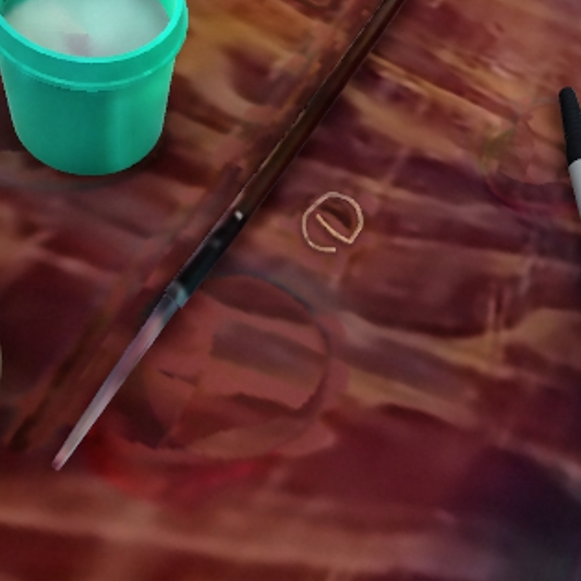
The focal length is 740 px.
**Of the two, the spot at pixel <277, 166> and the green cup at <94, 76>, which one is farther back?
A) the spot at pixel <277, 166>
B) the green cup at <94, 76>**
A)

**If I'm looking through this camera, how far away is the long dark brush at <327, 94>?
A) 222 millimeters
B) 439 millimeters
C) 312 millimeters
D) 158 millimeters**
C)

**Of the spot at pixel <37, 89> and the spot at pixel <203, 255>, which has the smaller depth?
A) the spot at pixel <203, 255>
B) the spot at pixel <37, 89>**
B)

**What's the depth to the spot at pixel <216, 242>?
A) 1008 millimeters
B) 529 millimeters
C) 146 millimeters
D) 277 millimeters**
D)

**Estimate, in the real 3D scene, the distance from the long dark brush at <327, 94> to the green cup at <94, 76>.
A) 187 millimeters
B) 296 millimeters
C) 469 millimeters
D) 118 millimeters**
D)

